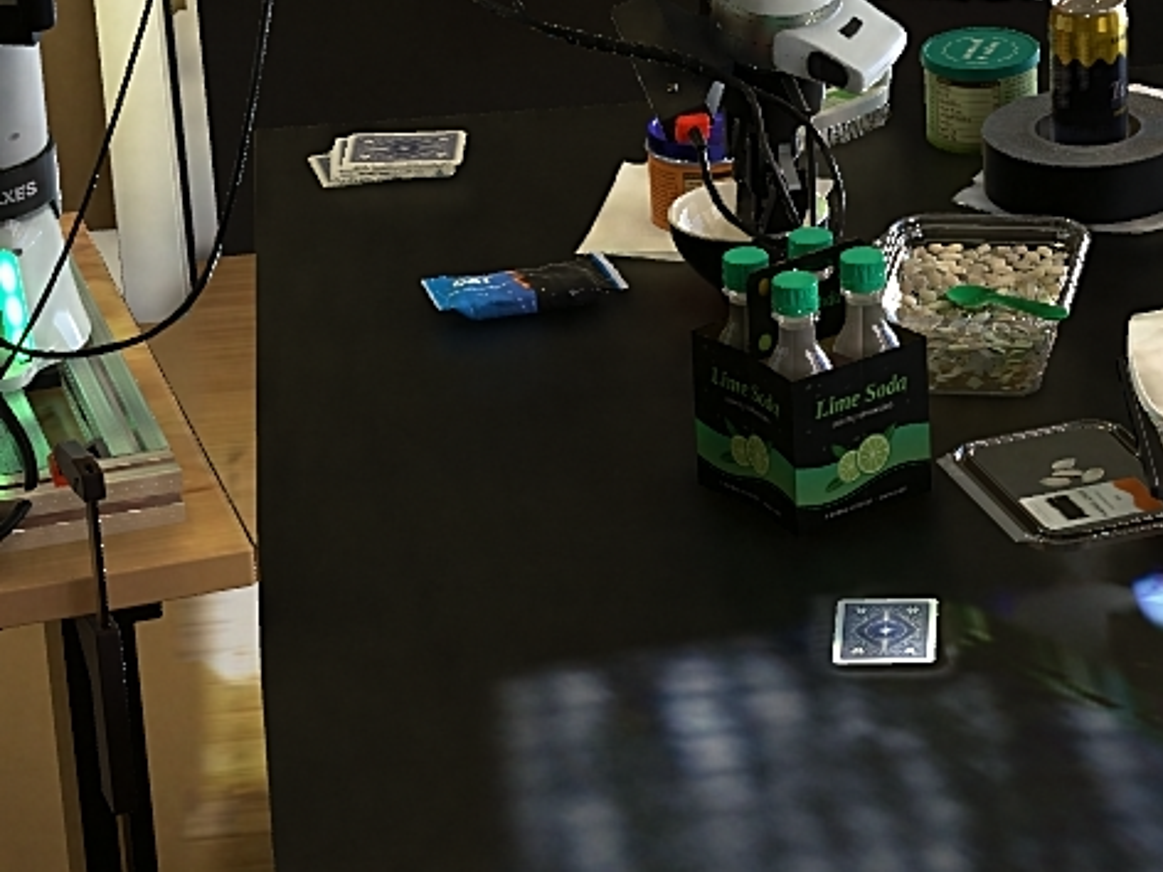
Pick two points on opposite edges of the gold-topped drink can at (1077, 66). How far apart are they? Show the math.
Real size ≈ 5.7 cm
Opposite edges: (1049, 66), (1127, 66)
Apparent size = 1127 - 1049 = 78 px
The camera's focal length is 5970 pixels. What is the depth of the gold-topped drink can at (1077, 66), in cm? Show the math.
Distance from the camera = focal length · real size / apparent size = 5970 · 5.7 / 78 = 436.3 cm
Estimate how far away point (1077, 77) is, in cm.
434.7
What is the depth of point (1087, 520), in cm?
385.7
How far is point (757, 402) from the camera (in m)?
3.873
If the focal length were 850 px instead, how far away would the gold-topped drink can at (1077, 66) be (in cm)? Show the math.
Distance from the camera = focal length · real size / apparent size = 850 · 5.7 / 78 = 62.1 cm
